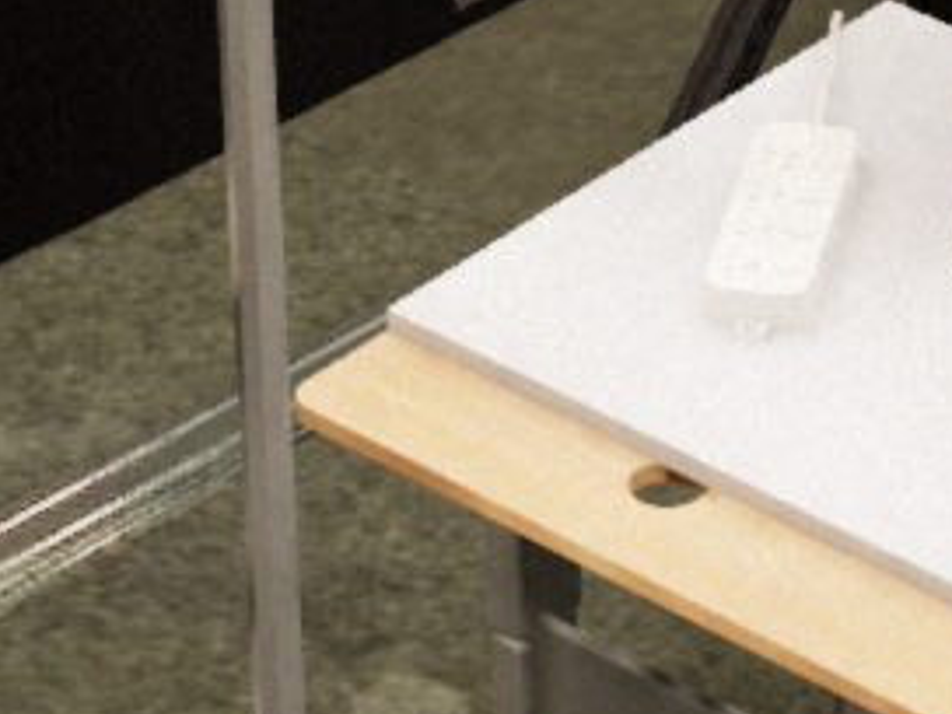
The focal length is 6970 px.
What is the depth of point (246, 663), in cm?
519.0
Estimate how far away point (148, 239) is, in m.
5.686
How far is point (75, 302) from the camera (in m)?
5.609
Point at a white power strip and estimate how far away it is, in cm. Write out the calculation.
Location: (803, 176)
Endpoints: (728, 212), (835, 248)
Span in the image = sqrt((835 - 728)^2 + (248 - 212)^2) = 113 px
Real span: about 7.2 cm
Distance from the camera = focal length * real span / span in the image = 6970 * 7.2 / 113 = 444.1 cm
